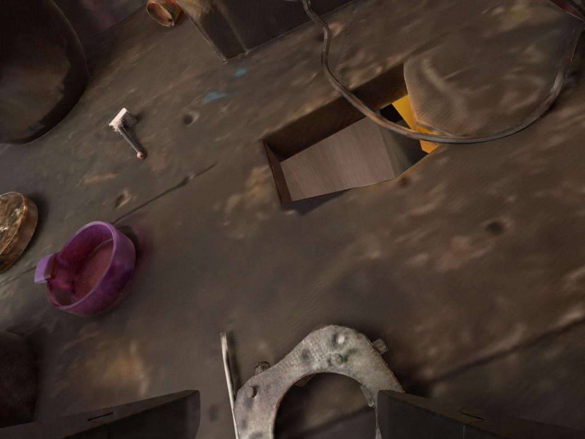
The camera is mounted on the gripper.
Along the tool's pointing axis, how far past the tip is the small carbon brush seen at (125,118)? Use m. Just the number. 0.195
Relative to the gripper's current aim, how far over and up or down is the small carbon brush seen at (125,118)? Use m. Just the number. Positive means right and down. -0.129, -0.126
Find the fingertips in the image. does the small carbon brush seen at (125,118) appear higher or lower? higher
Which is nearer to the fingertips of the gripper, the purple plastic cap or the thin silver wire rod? thin silver wire rod
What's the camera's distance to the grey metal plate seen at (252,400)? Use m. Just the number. 0.155
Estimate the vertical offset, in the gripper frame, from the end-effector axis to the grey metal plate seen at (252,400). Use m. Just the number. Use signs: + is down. 0.015
